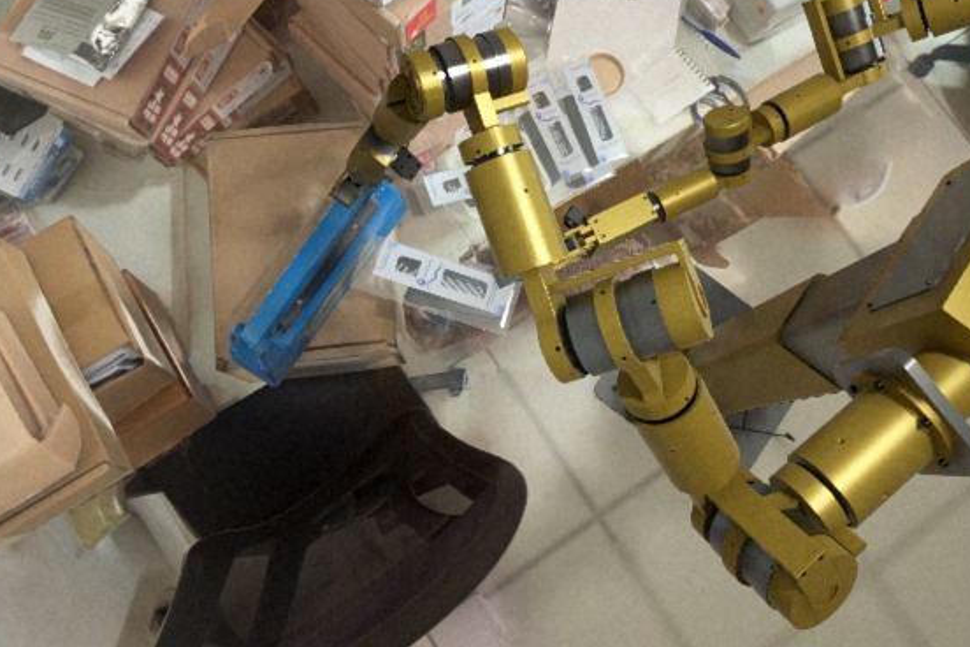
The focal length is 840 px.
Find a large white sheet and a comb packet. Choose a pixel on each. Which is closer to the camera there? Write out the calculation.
Large white sheet: pixel (621, 21), depth ~ 152.3 cm
Comb packet: pixel (473, 289), depth ~ 114.6 cm
Compare the depths: 114.6 < 152.3
Closer to the camera: comb packet
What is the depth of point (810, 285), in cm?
150.1
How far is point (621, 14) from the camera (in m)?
1.52
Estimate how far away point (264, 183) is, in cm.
127.2
